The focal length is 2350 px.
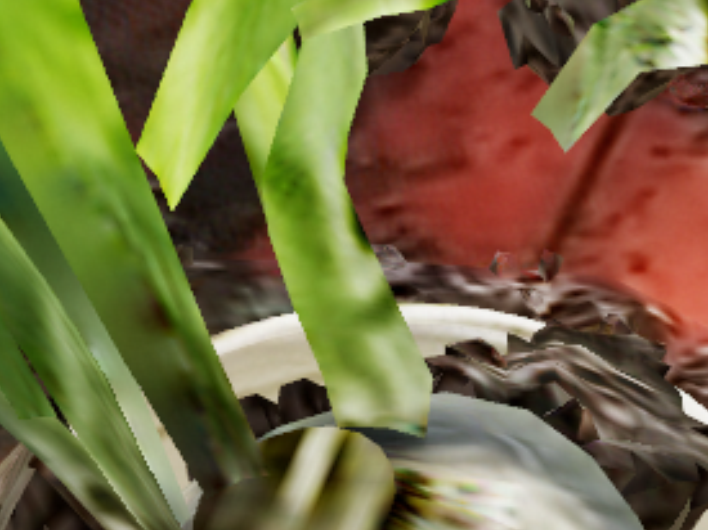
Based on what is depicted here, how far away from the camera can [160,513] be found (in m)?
0.19

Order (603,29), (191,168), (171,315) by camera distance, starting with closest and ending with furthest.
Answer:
1. (191,168)
2. (171,315)
3. (603,29)

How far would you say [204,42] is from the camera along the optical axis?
0.17m

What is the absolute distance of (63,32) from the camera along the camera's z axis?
0.537 ft

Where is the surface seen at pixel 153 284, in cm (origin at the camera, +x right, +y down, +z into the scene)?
(-1.5, 0.1, 18.2)

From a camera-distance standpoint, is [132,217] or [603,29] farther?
[603,29]

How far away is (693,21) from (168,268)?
68mm

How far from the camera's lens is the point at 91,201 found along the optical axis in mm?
175

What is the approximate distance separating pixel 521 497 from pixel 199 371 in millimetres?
30

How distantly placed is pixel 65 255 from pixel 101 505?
1.25 inches

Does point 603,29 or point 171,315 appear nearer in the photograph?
point 171,315

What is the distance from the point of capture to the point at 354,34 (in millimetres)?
158

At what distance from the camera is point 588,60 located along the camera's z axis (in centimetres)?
21.9

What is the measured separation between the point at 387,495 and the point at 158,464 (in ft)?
0.06

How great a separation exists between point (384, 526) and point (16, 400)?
1.24 inches

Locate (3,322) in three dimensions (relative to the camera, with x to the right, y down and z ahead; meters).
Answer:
(-0.026, 0.004, 0.177)

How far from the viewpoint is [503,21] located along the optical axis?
0.35m

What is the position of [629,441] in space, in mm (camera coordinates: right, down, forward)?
(27, 17, 229)

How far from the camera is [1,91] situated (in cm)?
16.6

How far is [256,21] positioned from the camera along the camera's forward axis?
16.4cm

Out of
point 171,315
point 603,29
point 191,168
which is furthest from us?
point 603,29

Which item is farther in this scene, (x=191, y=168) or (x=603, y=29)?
(x=603, y=29)
